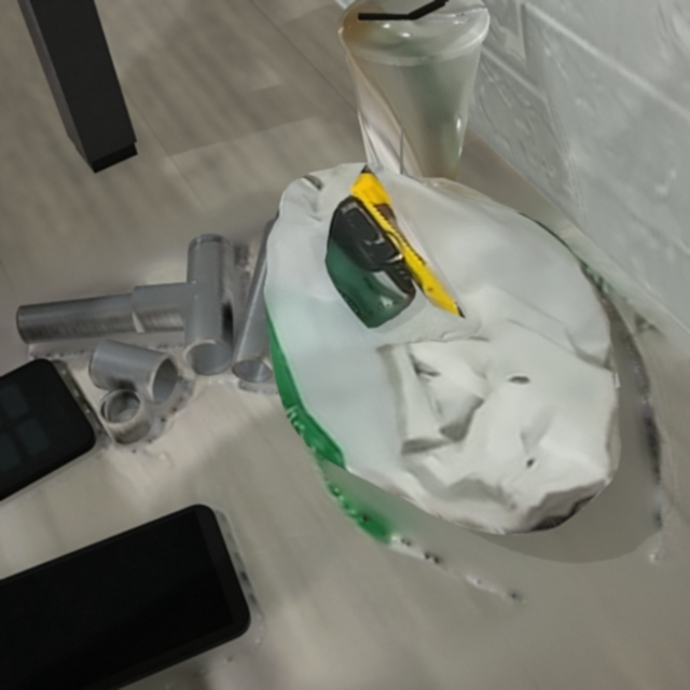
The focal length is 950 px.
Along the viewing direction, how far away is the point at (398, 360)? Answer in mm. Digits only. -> 543
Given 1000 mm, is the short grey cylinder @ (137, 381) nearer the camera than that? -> yes
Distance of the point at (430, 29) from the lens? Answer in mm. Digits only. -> 592
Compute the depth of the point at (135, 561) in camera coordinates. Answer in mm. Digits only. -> 521
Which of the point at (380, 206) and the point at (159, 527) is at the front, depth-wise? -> point at (159, 527)
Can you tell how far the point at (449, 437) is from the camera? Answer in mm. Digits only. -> 510
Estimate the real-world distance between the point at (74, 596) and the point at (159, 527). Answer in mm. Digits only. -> 57
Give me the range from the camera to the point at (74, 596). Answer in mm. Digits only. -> 510
